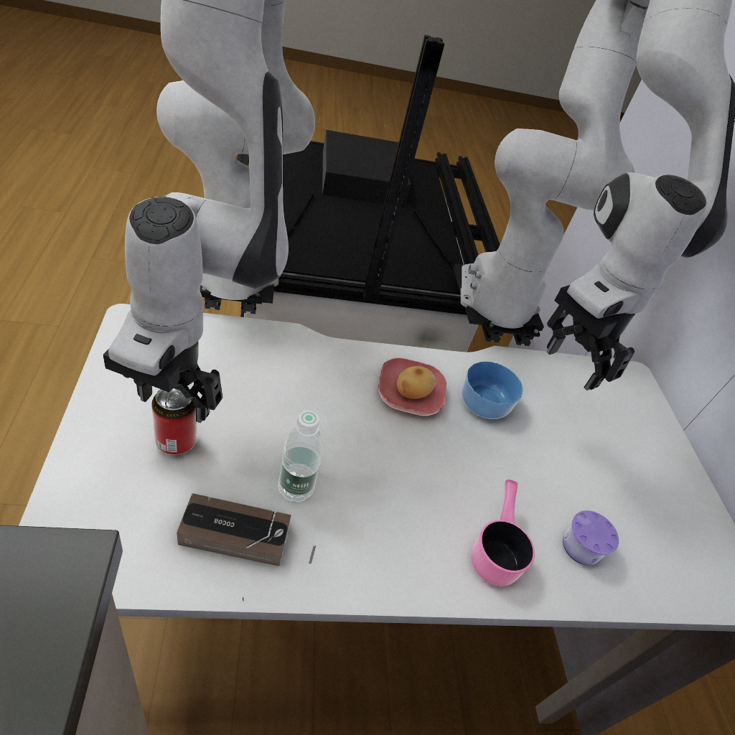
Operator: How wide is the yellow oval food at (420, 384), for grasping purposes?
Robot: 2.8 inches
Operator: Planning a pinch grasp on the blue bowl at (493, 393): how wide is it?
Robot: 4.1 inches
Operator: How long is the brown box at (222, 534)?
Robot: 5.9 inches
